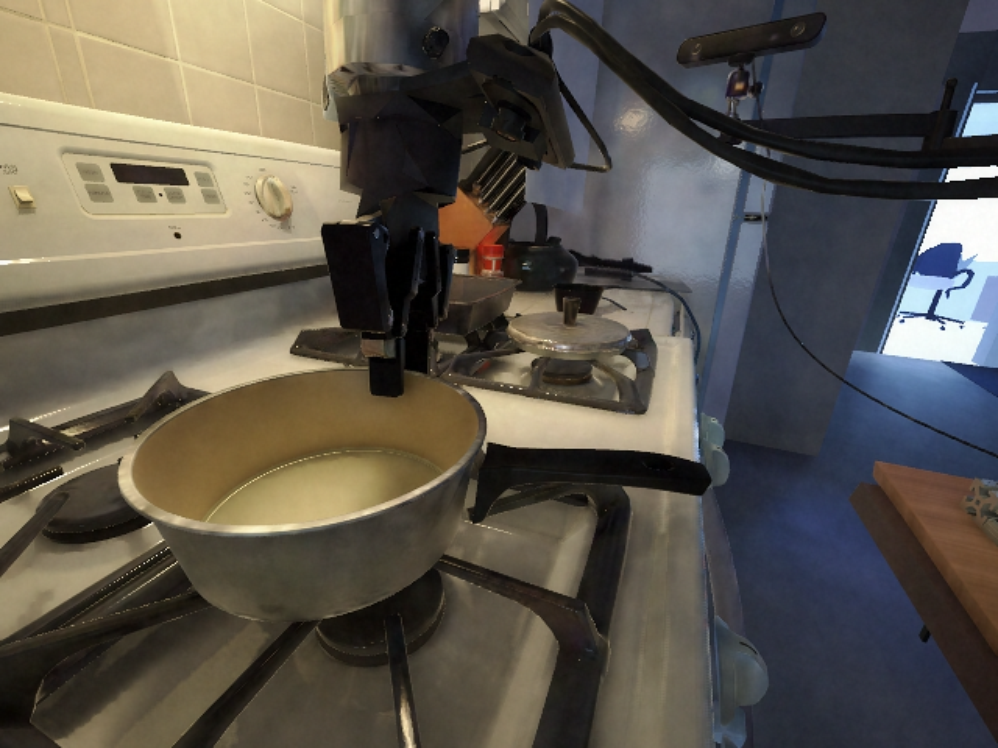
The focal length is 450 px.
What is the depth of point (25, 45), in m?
0.428
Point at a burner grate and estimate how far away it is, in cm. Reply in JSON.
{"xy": [633, 399], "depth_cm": 44.8}
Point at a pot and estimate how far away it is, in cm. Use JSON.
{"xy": [272, 486], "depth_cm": 26.7}
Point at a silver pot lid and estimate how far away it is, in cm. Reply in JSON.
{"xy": [545, 329], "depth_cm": 54.4}
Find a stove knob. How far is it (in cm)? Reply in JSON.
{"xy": [738, 666], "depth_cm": 25.6}
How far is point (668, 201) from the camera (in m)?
1.313
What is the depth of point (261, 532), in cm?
15.1
